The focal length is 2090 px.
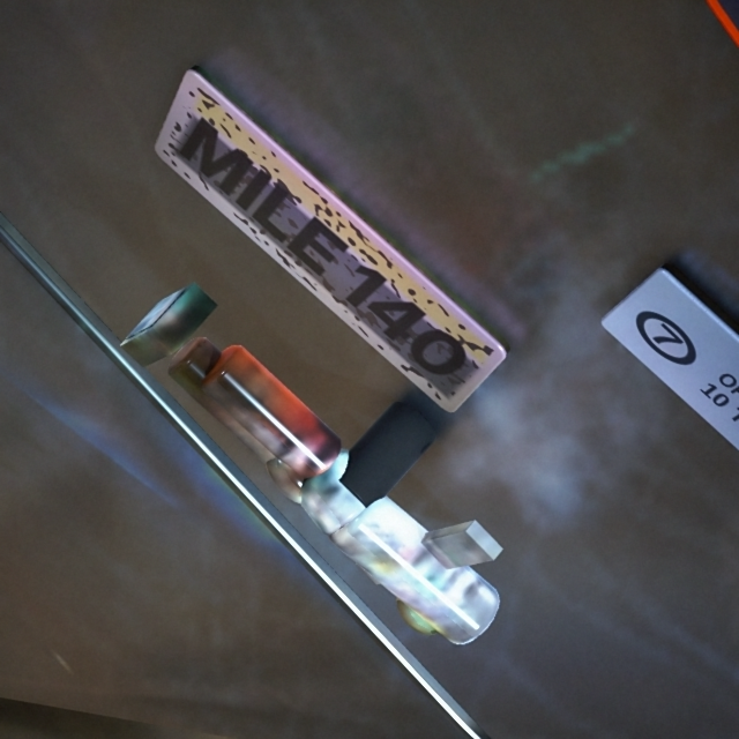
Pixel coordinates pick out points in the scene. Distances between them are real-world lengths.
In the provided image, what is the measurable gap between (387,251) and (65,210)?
5.55 inches

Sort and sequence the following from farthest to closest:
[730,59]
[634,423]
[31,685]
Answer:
[31,685] → [634,423] → [730,59]

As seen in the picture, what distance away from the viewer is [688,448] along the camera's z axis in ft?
1.289

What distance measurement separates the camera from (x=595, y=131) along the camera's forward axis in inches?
13.19

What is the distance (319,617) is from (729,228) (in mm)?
330

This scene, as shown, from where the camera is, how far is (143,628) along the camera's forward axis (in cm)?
80.7

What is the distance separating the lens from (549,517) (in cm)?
46.2

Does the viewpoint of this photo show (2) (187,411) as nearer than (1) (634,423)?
No

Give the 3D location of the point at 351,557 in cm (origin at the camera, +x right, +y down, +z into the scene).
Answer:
(-0.4, 4.2, 46.5)

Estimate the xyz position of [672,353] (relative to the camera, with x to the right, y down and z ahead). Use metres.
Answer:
(0.053, -0.003, 0.364)

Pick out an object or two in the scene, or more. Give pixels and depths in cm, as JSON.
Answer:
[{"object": "rectangular magnet", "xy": [195, 143], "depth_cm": 43.7}, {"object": "airplane shaped magnet", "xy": [247, 402], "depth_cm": 45.1}, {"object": "flat rectangular label", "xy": [694, 361], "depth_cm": 36.1}]

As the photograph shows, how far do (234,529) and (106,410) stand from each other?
5.3 cm

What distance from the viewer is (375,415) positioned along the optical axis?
1.596 feet

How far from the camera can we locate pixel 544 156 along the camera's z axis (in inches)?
13.83

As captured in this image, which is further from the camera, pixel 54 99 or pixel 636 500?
pixel 54 99

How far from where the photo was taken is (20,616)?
3.140 feet

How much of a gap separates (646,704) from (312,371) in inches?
4.51

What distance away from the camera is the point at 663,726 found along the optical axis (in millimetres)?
507
